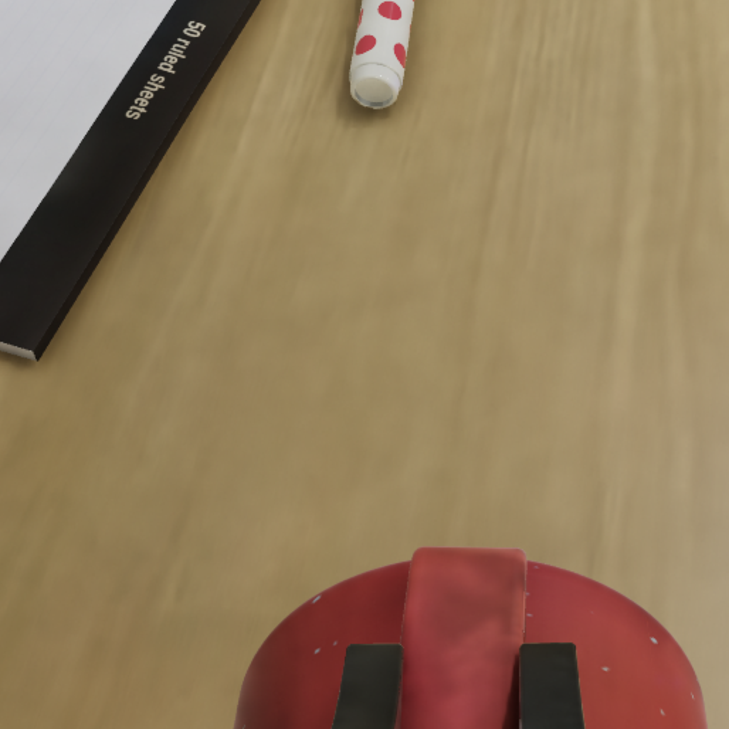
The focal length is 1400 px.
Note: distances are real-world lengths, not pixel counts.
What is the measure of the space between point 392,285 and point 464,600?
22.4 centimetres

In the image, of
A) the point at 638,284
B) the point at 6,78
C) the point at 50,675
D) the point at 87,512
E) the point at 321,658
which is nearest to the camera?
the point at 321,658

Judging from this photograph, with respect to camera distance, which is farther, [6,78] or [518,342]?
[6,78]

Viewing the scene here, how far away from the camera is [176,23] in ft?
1.519

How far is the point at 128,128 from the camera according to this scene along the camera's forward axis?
439mm

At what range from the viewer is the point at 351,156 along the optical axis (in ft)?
1.421

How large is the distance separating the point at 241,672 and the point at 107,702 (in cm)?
3.2

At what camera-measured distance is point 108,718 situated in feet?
1.121

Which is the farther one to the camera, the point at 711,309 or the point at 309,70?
the point at 309,70

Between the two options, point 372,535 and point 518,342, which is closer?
point 372,535

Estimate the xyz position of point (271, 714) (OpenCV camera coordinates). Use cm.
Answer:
(-1.4, 5.5, 22.6)

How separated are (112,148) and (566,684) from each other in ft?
1.000

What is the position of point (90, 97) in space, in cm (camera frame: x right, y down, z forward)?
(-8.6, -8.4, 44.7)

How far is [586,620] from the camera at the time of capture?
0.735 feet

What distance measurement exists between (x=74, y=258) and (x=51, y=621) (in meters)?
0.110

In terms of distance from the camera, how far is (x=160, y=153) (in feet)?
1.433

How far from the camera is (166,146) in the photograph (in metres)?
0.439

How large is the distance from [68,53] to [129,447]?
5.81 inches

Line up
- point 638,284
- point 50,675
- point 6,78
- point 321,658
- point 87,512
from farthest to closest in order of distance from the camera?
1. point 6,78
2. point 638,284
3. point 87,512
4. point 50,675
5. point 321,658

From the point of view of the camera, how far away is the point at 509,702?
17.3 centimetres

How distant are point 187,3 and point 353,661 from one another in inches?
13.25

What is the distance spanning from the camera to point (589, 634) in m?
0.222

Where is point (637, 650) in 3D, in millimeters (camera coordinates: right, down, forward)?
(44, 46, 226)
